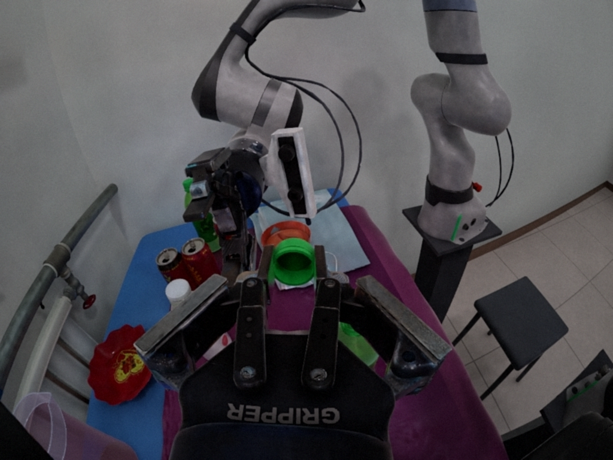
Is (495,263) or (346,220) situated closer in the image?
(346,220)

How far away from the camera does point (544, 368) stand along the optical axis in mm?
811

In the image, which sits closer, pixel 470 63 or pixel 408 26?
pixel 470 63

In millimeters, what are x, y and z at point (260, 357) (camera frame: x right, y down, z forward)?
(-17, 48, 91)

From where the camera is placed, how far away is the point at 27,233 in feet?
1.207

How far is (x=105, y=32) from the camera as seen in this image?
1.450ft

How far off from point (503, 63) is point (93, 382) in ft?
5.619

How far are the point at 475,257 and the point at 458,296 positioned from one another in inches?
14.01

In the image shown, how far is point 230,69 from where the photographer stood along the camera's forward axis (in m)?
0.335

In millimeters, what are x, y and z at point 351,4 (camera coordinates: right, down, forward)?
(68, -338, 296)

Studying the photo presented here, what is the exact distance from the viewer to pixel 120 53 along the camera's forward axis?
49.9 cm

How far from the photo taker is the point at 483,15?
2.085 ft

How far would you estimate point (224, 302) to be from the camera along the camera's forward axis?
13.0 centimetres

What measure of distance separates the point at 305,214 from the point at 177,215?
627 mm

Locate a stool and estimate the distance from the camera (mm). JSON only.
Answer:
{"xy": [521, 303], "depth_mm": 703}

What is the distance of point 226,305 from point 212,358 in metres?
0.036

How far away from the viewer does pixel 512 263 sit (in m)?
1.374

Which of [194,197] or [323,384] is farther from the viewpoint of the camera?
[194,197]
